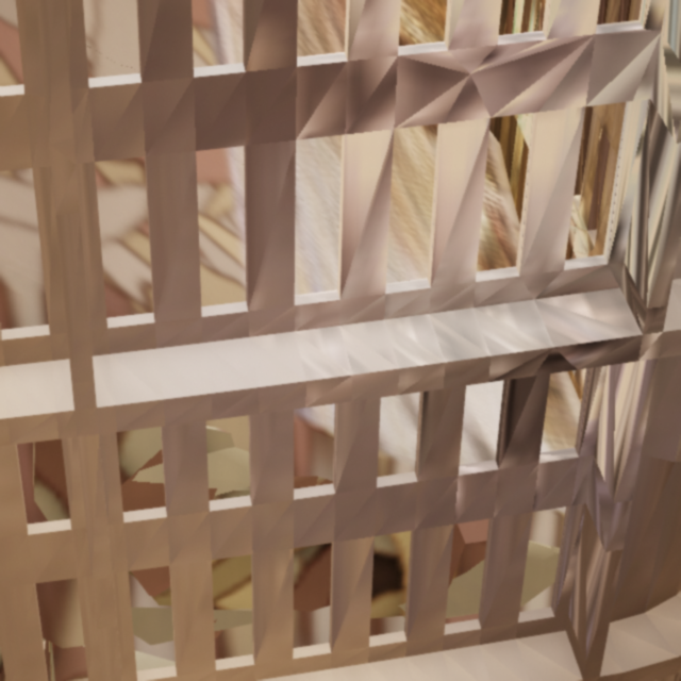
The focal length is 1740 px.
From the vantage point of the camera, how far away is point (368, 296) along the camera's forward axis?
10.46 inches

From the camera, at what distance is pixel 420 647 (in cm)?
32.2

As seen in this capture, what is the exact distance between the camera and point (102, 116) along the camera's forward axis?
0.237m

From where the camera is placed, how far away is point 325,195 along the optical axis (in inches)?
14.44

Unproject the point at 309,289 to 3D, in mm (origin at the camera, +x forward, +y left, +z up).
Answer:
(340, 6, 10)

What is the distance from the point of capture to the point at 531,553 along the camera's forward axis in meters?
0.326

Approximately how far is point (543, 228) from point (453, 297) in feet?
0.058

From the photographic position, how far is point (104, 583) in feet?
0.912

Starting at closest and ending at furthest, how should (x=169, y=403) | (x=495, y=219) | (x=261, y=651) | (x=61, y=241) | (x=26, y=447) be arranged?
(x=61, y=241) → (x=169, y=403) → (x=26, y=447) → (x=261, y=651) → (x=495, y=219)

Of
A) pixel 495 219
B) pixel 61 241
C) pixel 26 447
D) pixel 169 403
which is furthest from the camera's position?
pixel 495 219

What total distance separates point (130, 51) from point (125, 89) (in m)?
0.107

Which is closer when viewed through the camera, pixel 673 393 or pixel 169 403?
pixel 169 403

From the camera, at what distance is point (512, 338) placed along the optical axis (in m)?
0.265

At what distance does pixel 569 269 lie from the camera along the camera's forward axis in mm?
270

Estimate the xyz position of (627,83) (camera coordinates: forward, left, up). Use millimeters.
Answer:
(250, -41, 37)

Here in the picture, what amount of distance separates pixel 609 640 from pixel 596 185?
121 millimetres

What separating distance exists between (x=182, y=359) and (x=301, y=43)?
0.143m

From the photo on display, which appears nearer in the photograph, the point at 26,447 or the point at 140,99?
the point at 140,99

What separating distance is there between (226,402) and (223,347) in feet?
0.035

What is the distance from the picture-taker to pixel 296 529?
295 mm

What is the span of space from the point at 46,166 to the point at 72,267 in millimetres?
15

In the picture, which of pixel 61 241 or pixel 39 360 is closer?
pixel 61 241

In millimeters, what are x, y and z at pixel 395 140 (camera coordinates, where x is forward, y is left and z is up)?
(398, -13, 46)
